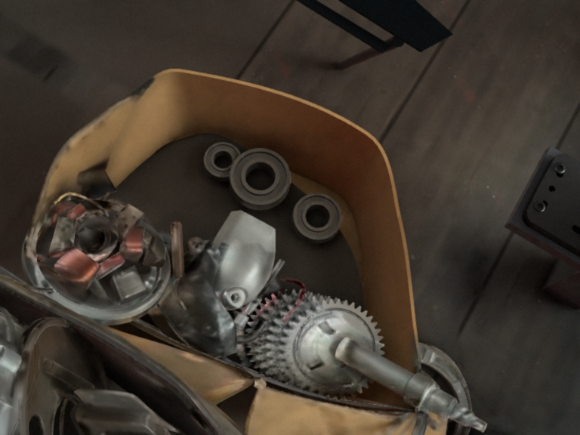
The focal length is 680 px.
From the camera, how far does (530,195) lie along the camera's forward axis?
0.555 metres

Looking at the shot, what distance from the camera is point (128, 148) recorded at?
58.8 cm

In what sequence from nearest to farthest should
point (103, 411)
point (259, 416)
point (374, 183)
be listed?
point (103, 411) → point (259, 416) → point (374, 183)

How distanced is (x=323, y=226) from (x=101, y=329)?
252mm

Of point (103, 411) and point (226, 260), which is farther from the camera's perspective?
point (226, 260)

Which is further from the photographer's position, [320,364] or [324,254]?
[324,254]

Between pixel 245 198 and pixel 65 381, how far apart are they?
0.233 metres

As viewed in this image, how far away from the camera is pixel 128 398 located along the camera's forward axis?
0.409 metres

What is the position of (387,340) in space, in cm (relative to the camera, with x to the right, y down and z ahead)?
(8.5, 10.8, 59.4)

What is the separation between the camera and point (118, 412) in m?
0.403

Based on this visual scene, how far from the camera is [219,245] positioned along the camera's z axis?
545mm

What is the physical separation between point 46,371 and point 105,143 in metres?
0.214

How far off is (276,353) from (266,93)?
0.711 feet

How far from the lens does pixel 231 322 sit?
52.3 centimetres

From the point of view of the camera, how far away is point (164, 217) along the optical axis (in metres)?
0.608

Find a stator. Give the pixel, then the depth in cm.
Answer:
[105,252], 49.3 cm

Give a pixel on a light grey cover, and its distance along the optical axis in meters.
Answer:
(245, 236), 0.546 meters

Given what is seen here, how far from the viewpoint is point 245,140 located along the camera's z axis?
0.647 meters

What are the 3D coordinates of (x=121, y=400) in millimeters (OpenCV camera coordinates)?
(-101, 110, 407)

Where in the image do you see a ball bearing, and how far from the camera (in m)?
[279,171], 0.611 m
